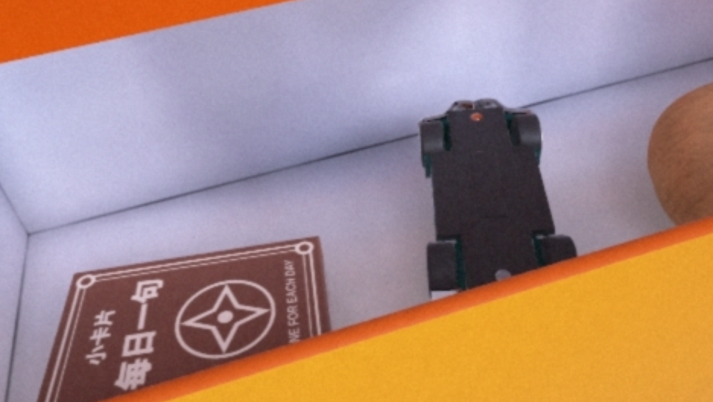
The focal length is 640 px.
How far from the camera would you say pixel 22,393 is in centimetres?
About 14.0 cm.

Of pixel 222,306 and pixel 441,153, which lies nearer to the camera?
Pixel 222,306.

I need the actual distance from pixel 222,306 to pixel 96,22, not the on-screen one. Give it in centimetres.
About 7.9 cm.

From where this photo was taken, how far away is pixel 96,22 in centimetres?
About 15.5 cm.

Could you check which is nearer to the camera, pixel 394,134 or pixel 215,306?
Pixel 215,306.

